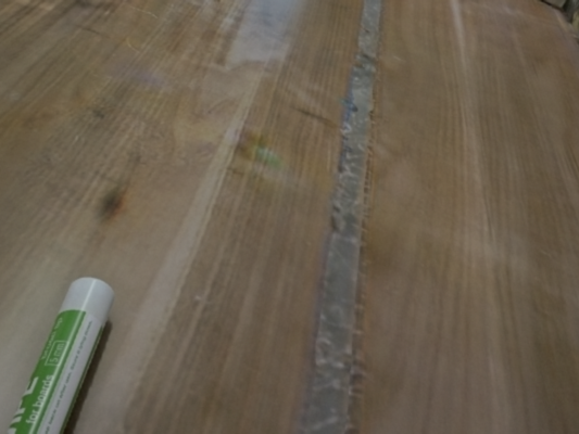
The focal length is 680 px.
Please report the distance between the lens and pixel 325,309.
Options: 1659 mm | 966 mm | 327 mm | 562 mm
327 mm

Let me know the depth of pixel 167,405.
Options: 128 mm | 525 mm | 1063 mm | 259 mm
259 mm

How far from the camera would you say pixel 556,62 is?
Options: 750 mm | 1064 mm
750 mm

what is distance between pixel 325,309 and pixel 339,1
Options: 421 mm | 1419 mm | 773 mm | 230 mm
421 mm

What's the range from the camera to pixel 339,1?
Options: 4940 mm | 2527 mm | 661 mm | 1292 mm
661 mm

Distance of pixel 556,62 relative to pixel 71,171?
Options: 131 mm | 595 mm | 279 mm
595 mm

Can you measure pixel 453,167 to pixel 167,405?
Options: 1071 mm | 296 mm | 563 mm | 155 mm
296 mm

Tell me if pixel 453,167 is nearer to the camera than 300 mm.
Options: No | Yes
No

